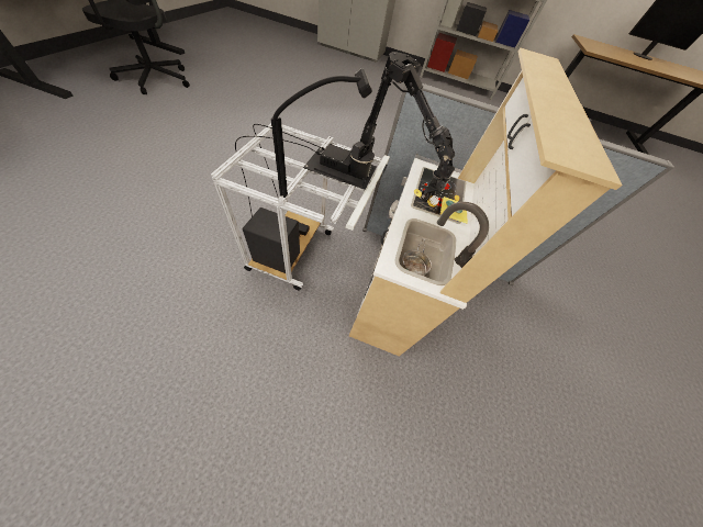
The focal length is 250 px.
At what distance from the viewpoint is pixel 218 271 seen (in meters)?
1.35

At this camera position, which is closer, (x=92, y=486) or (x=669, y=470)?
(x=92, y=486)

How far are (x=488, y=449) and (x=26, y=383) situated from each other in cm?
191.3

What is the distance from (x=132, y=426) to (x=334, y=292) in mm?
984

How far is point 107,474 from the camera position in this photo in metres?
0.86

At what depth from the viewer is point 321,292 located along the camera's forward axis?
4.516 ft

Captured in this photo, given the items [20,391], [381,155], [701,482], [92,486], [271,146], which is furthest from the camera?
[381,155]

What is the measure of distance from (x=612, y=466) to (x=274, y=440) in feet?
4.95

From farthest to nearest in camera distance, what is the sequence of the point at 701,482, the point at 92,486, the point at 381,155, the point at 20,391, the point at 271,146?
the point at 381,155, the point at 271,146, the point at 701,482, the point at 20,391, the point at 92,486

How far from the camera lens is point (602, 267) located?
5.993 feet

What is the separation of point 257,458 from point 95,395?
0.70 m

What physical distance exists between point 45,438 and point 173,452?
44.9cm

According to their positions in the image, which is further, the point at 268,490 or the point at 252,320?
the point at 252,320

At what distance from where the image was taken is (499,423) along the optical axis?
114.0cm

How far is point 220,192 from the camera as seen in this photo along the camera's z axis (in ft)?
3.03

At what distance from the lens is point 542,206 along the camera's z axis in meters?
0.43

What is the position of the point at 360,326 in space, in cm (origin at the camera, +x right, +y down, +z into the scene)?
(4.2, 28.6, 111.3)

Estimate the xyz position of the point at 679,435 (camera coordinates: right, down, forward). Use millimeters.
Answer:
(1639, 860, 1230)

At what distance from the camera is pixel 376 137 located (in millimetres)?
2371

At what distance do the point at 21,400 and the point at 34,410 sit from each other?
7.2 cm

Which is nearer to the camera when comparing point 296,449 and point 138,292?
point 296,449

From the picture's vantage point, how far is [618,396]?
129.4 cm

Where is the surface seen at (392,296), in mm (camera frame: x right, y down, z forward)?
(138, 112, 825)
